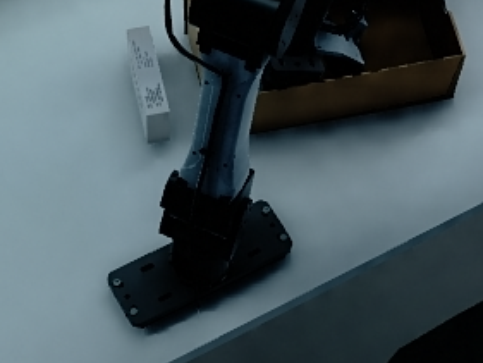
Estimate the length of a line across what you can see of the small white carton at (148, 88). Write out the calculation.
Physical size ≈ 13.3 cm
Edges: (135, 27), (161, 141)
Apparent size = √((161 - 135)² + (141 - 27)²) = 117 px
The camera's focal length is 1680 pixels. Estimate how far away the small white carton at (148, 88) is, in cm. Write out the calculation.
Depth = focal length · physical size / apparent size = 1680 · 13.3 / 117 = 191.0 cm
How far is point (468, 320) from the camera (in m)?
2.231
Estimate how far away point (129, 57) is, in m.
1.950
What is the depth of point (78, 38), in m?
1.991
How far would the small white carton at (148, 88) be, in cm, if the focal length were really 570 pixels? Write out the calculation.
Depth = focal length · physical size / apparent size = 570 · 13.3 / 117 = 64.8 cm
